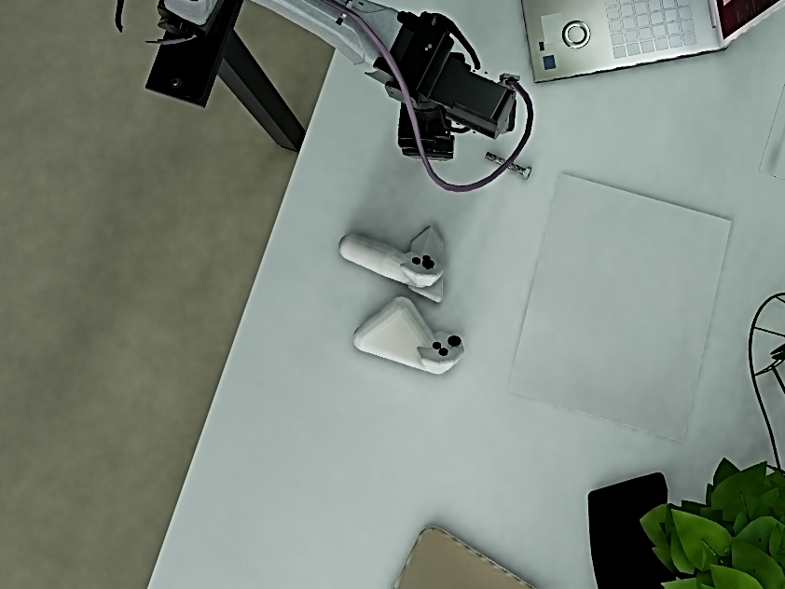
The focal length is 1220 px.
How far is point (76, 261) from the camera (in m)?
2.332
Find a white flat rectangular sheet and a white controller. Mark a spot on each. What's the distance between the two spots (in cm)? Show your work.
White flat rectangular sheet: at (635, 291), depth ≈ 154.8 cm
White controller: at (430, 349), depth ≈ 150.6 cm
Gap in the image plane ≈ 26.9 cm
Depth gap = 154.8 − 150.6 = 4.2 cm
Distance = √(gap in the image plane² + depth gap²) = √(26.9² + 4.2²) = 27.2 cm
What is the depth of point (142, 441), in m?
2.285
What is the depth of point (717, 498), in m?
1.277
